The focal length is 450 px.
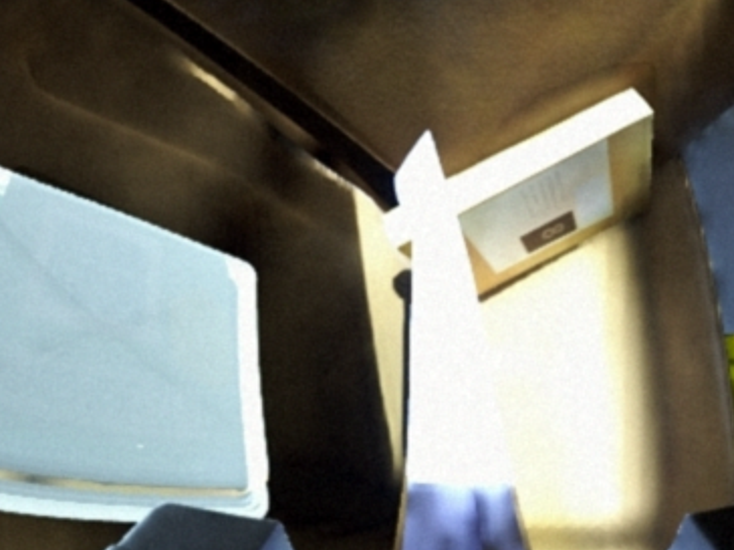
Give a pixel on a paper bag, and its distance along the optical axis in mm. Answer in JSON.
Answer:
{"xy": [464, 490], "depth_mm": 126}

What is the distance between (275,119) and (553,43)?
0.782ft

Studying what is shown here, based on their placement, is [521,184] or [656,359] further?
[656,359]

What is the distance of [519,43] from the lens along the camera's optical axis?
240 mm

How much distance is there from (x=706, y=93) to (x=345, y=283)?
0.369 meters

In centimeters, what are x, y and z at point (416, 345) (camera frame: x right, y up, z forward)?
(1.7, -2.4, 15.0)

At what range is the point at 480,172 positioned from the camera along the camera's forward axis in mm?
330

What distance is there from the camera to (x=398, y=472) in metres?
0.229

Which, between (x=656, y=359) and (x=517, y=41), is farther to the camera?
(x=656, y=359)

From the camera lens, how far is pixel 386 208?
516 millimetres

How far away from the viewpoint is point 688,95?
29.8cm

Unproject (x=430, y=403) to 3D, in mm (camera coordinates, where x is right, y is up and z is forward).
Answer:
(20, -42, 140)

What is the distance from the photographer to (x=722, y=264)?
127.4 cm

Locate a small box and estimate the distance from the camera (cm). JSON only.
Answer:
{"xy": [519, 224], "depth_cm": 36.4}

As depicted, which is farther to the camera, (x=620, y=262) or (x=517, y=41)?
(x=620, y=262)

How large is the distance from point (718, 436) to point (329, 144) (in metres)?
0.529

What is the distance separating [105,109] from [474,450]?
0.216m

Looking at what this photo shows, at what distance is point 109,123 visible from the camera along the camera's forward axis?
172 mm

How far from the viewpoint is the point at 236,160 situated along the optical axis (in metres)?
0.236
